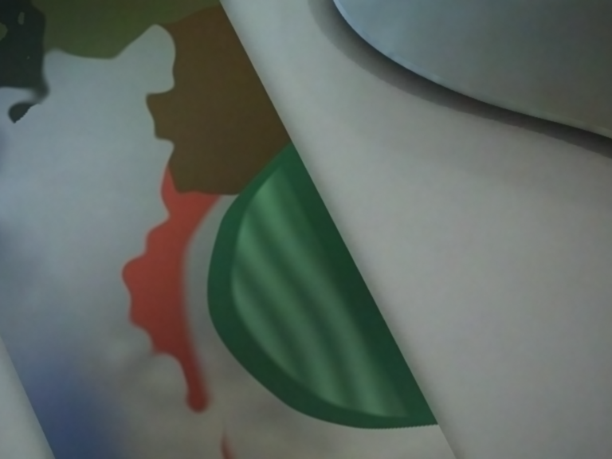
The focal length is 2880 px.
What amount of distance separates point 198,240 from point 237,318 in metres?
0.02

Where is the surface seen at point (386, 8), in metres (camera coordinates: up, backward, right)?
(0.049, -0.640, 0.018)

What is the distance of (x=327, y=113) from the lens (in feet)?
2.11

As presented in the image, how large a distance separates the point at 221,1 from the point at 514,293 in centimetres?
9.9

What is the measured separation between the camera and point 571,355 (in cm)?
61.5

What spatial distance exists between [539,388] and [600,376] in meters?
0.01

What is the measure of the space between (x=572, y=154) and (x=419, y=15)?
0.05m

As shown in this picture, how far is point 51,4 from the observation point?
65.8 cm

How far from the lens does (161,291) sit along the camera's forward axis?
0.63m

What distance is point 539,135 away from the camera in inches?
25.09

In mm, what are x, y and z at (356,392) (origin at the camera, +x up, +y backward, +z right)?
(-35, -613, 11)

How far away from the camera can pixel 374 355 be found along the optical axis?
616 millimetres

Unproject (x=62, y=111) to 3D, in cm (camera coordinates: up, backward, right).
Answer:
(2.6, -64.7, -5.5)

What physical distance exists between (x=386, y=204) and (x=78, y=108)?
0.241 feet

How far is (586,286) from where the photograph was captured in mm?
621

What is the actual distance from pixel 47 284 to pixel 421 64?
95 mm

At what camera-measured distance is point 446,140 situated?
639 millimetres

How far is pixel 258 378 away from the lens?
24.26 inches
